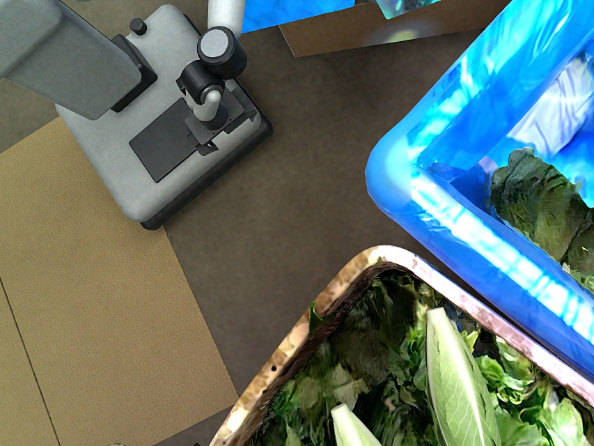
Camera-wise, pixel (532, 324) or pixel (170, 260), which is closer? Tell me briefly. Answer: Pixel (532, 324).
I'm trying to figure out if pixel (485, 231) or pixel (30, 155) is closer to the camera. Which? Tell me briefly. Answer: Looks like pixel (485, 231).
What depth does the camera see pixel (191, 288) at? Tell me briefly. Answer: 1.41 m or so.
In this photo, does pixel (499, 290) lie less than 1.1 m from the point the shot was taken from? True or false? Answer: true
